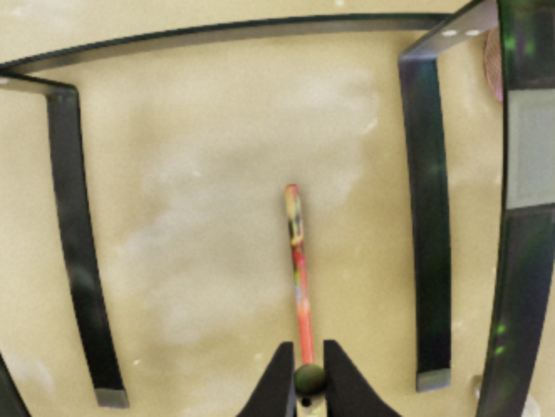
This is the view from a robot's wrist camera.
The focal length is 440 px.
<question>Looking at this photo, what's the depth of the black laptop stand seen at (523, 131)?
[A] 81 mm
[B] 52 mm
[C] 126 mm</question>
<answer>C</answer>
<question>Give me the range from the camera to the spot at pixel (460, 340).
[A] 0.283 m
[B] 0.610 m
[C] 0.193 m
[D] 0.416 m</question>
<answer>A</answer>
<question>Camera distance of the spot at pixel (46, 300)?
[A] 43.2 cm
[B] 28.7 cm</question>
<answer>B</answer>
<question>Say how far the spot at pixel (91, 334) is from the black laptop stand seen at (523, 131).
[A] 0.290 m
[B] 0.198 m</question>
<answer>A</answer>
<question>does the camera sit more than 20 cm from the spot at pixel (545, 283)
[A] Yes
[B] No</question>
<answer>B</answer>
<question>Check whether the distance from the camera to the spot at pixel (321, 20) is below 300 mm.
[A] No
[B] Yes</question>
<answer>B</answer>
